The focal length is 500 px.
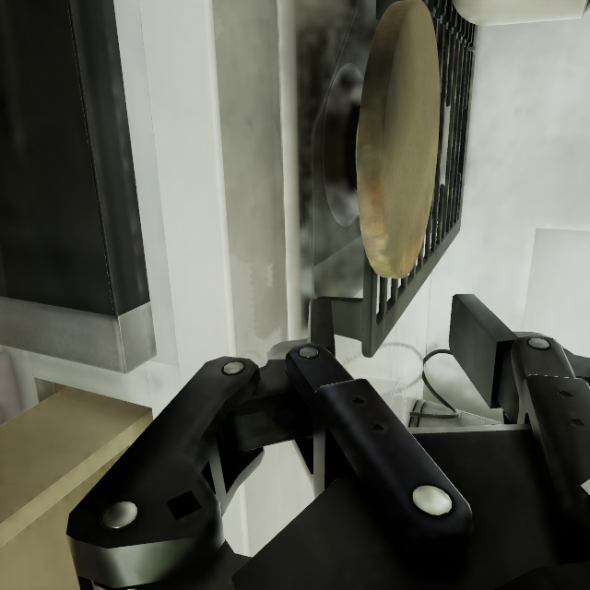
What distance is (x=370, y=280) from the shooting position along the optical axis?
0.33 meters

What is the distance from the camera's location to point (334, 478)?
4.20 inches

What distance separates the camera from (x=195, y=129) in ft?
0.77

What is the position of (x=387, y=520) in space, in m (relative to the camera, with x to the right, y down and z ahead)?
(0.014, 0.034, 0.076)

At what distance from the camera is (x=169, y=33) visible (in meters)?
0.23

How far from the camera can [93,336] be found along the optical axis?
0.32m

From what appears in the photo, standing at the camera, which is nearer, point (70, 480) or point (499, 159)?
point (70, 480)

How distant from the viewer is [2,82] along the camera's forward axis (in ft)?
0.94

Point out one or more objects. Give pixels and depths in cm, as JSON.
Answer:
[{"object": "round tan disc", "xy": [388, 205], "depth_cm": 28.9}]

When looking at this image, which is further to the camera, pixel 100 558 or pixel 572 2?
pixel 572 2

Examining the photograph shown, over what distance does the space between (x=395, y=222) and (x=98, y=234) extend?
17.8cm

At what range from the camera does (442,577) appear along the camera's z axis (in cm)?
6.8

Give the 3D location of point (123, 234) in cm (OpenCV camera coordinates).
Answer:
(-10.4, -3.7, 30.3)

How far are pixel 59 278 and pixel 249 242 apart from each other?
0.14m

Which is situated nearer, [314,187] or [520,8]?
[314,187]

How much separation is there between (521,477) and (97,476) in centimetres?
43.2

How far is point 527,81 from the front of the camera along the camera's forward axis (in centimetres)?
70.7
